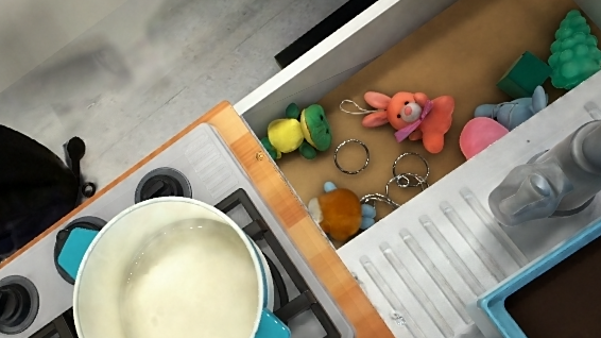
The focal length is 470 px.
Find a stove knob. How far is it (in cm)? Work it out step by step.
Pixel: (5, 307)
Opposite edges: (3, 325), (16, 283)
Apparent size = √((16 − 3)² + (325 − 283)²) = 44 px
Physical size ≈ 3.5 cm
Depth = focal length × physical size ÷ apparent size = 470 × 3.5 ÷ 44 = 37.4 cm
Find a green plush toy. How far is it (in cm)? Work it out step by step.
Pixel: (286, 130)
Opposite edges: (267, 132), (331, 130)
Apparent size = √((331 − 267)² + (132 − 130)²) = 64 px
Physical size ≈ 6.2 cm
Depth = focal length × physical size ÷ apparent size = 470 × 6.2 ÷ 64 = 45.5 cm
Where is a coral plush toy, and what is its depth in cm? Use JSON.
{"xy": [415, 108], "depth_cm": 42.5}
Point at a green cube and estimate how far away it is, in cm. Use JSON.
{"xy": [524, 68], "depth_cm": 42.7}
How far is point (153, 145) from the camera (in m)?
1.05
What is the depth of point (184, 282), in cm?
34.5
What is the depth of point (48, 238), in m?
0.40
